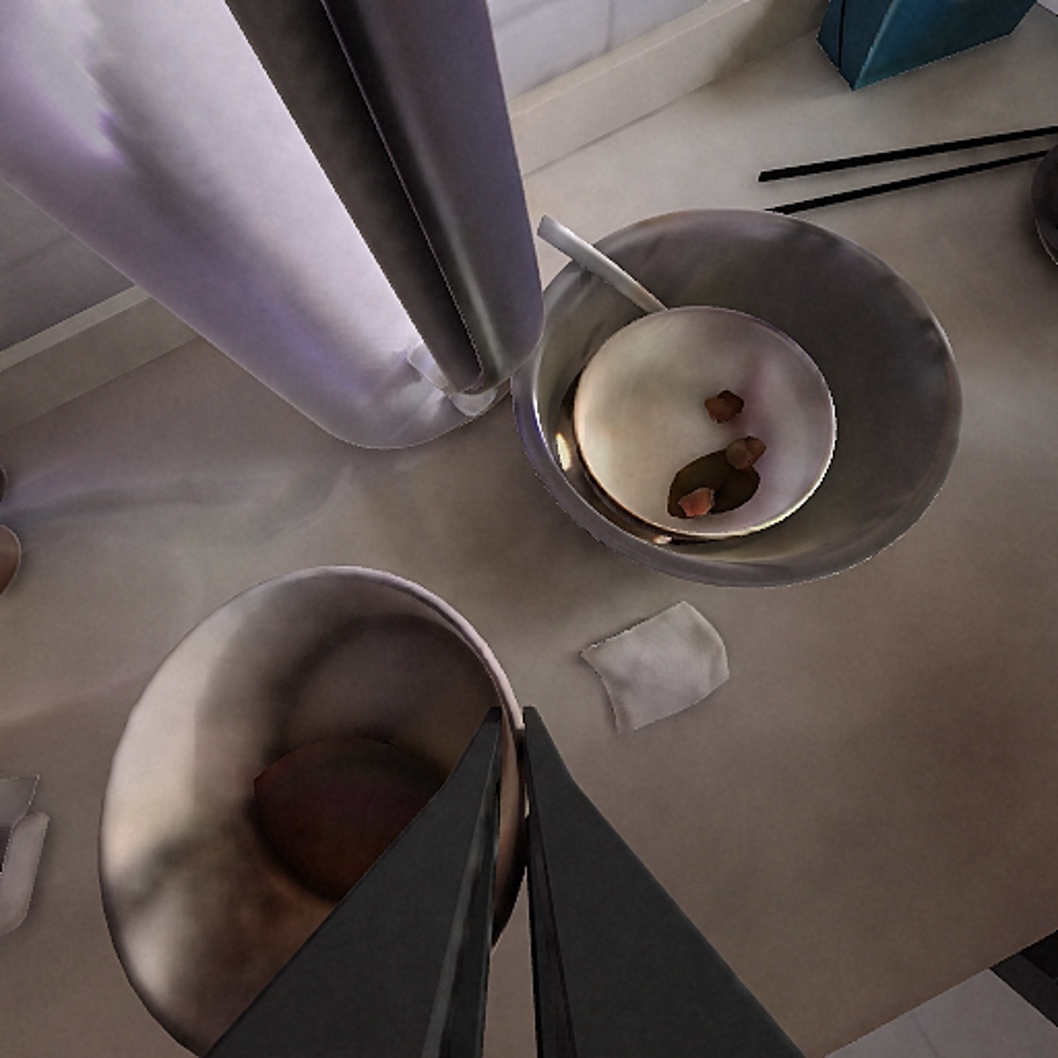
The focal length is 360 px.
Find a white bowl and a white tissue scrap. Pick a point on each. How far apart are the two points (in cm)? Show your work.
White bowl: pixel (658, 412), depth ~ 22.8 cm
White tissue scrap: pixel (687, 654), depth ~ 21.1 cm
Offset in the image plane ~ 14.9 cm
Depth offset = 22.8 - 21.1 = 1.7 cm
Straight-line distance = sqrt(offset in the image plane**2 + depth offset**2) = sqrt(14.9**2 + 1.7**2) = 15.0 cm
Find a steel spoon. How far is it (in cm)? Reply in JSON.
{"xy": [633, 288], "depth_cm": 20.7}
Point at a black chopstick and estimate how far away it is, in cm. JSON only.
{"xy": [893, 153], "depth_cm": 27.0}
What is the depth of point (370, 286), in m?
0.14
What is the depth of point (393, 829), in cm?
11.4
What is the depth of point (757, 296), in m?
0.23
